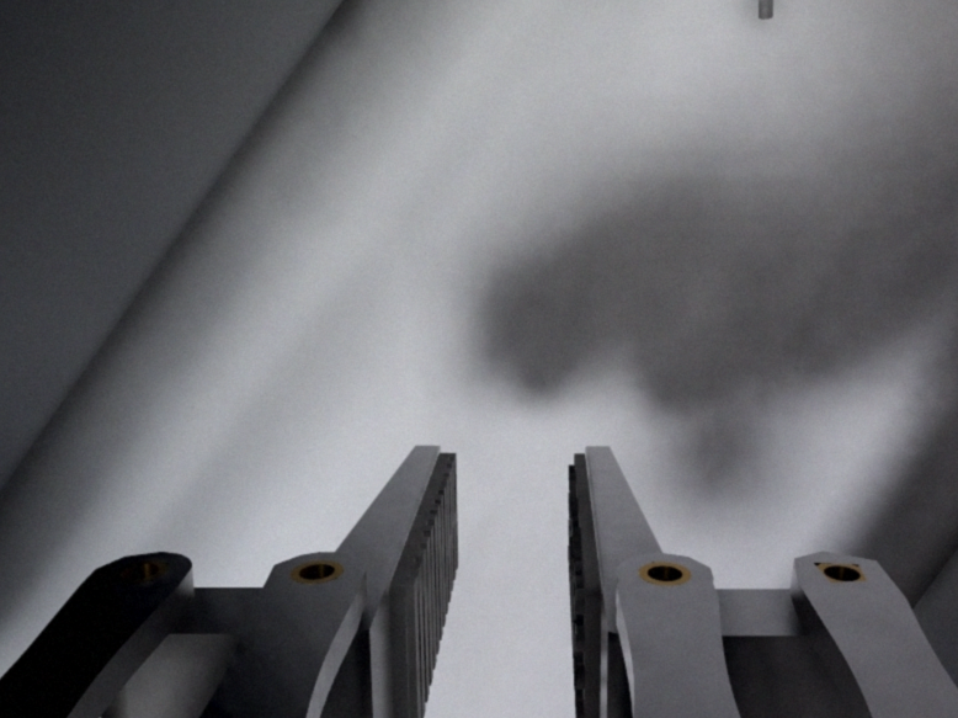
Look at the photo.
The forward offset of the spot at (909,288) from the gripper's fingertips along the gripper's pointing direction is 7.1cm.
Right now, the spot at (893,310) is 12.0cm from the gripper tips.
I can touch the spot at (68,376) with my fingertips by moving 11.4cm to the left, 1.0cm up and 6.6cm forward.
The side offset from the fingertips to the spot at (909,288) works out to 9.7cm to the right.
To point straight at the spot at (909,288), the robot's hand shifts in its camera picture up.
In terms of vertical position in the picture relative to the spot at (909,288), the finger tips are further down.
